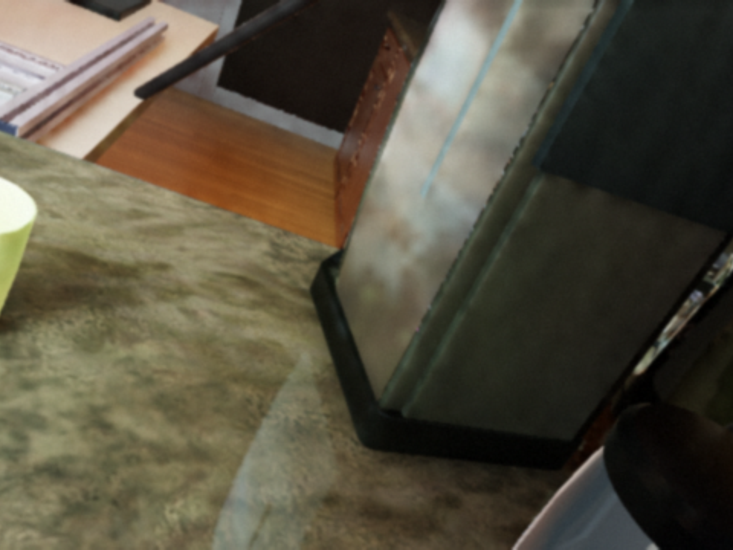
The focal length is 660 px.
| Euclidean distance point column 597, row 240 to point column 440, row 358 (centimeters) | 12.1 |
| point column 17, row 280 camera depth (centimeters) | 45.6 |
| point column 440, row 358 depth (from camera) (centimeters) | 42.5 |
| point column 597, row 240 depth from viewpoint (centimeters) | 40.3 |
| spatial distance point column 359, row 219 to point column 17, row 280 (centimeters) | 26.0 |
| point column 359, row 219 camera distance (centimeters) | 54.1 |
